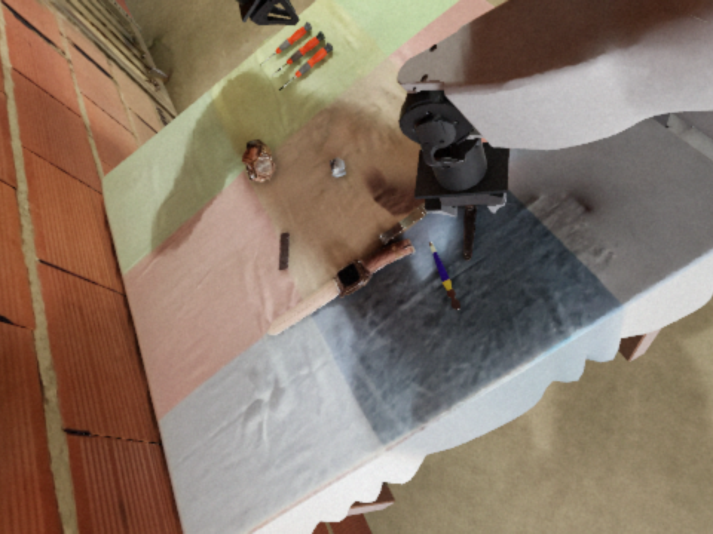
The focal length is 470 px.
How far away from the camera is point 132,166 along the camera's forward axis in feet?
3.217

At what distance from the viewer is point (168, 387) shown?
0.732 m

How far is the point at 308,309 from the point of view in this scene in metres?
0.689

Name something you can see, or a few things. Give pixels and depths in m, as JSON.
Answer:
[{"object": "pink strap smartwatch", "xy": [354, 281], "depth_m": 0.668}, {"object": "rose gold wristwatch", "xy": [260, 159], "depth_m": 0.817}]

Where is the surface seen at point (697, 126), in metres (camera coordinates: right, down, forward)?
(0.733, -0.304, 1.086)

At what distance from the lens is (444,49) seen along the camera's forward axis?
1.304 feet

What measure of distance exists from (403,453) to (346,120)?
53.0cm

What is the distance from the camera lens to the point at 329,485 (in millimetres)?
592

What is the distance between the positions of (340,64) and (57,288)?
0.621 m

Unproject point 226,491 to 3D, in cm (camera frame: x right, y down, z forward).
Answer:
(-17.8, 30.7, 63.3)

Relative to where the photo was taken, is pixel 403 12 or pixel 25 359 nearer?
pixel 25 359

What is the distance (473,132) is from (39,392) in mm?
606

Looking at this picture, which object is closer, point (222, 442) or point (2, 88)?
point (222, 442)

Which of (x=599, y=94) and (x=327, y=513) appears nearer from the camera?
(x=599, y=94)

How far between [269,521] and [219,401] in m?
0.181

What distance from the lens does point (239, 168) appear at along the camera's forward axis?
85.8 centimetres

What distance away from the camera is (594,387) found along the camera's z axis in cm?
119.4

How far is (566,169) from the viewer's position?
0.634m
